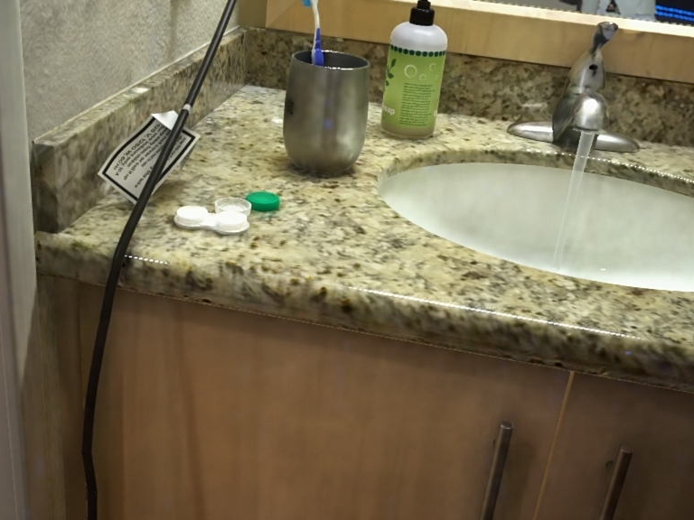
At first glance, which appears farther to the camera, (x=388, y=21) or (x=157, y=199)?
(x=388, y=21)

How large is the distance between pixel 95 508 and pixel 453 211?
54.8 centimetres

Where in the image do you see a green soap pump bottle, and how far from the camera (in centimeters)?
[406, 107], 99.4 centimeters

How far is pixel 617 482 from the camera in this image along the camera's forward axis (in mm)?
667

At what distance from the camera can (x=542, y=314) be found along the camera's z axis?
0.642 meters

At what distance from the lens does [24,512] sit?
0.734 meters

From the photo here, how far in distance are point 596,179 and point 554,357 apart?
1.510 ft

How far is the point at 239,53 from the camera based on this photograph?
1.108 meters

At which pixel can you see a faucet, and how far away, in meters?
(586, 114), 0.928 meters

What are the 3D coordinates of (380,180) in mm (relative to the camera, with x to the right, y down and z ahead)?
(36, -85, 904)

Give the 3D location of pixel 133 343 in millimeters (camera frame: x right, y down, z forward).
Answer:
(-185, 72, 735)

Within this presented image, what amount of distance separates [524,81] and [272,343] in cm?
57.0

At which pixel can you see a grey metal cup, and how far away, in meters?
[342, 85], 0.826 meters

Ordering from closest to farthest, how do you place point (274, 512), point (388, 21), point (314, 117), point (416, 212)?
point (274, 512) → point (314, 117) → point (416, 212) → point (388, 21)

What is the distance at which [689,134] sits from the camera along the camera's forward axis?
3.579 ft

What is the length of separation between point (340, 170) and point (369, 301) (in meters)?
0.261

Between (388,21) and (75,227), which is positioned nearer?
(75,227)

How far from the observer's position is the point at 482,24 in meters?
1.077

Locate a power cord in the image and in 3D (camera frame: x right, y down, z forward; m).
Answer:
(135, 218), at (-0.168, -0.033, 0.671)

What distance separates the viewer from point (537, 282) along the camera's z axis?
27.23 inches

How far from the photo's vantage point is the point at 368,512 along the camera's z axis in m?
0.765
